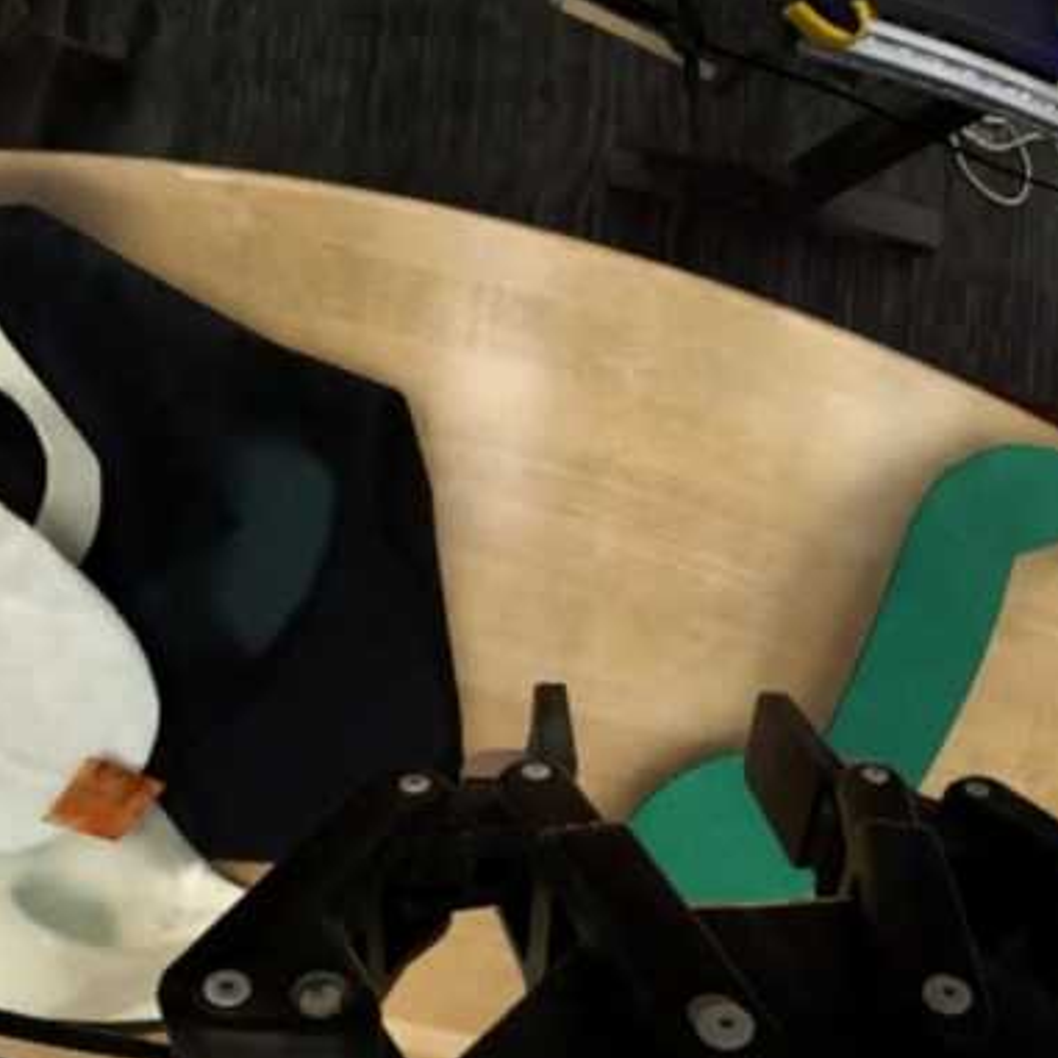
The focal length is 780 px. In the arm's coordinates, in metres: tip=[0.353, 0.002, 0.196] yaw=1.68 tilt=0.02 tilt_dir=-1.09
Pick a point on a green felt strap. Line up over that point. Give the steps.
Green felt strap: at (906, 678)
Spot straight below the gripper: (599, 560)
Offset right in the image ≈ 0.117 m
Offset up in the image ≈ -0.026 m
Image right, in the arm's axes = (cos(yaw), sin(yaw)) = (cos(1.68), sin(1.68)) = (-0.109, 0.994)
Image up, in the arm's axes = (-sin(yaw), cos(yaw)) = (-0.994, -0.109)
Move = offset right × image right + offset up × image up = 0.117 × (-0.109, 0.994) + (-0.026) × (-0.994, -0.109) = (0.013, 0.119) m
Target = tip + move = (0.353, 0.002) + (0.013, 0.119) = (0.366, 0.121) m
Length of the move = √(0.013² + 0.119²) = 0.120 m
Lined up before the move (within 0.02 m)? 0.120 ≥ 0.02, so no
